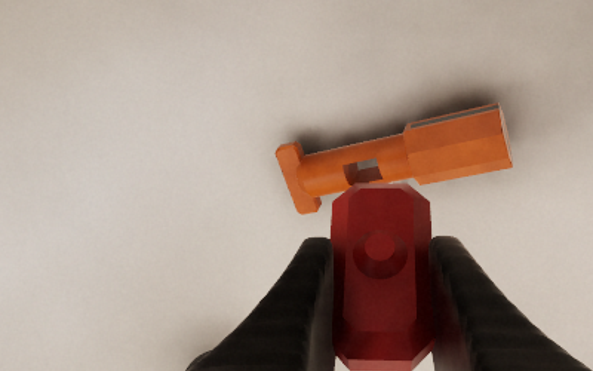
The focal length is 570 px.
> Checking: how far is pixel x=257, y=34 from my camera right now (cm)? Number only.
19.2
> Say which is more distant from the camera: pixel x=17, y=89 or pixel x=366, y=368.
pixel x=17, y=89
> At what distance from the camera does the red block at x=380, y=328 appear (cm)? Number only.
10.9
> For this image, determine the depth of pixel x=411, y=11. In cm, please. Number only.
17.5
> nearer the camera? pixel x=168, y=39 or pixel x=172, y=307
pixel x=168, y=39
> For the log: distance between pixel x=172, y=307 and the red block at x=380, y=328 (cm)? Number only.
16.0
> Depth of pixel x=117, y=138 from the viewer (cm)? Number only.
22.4
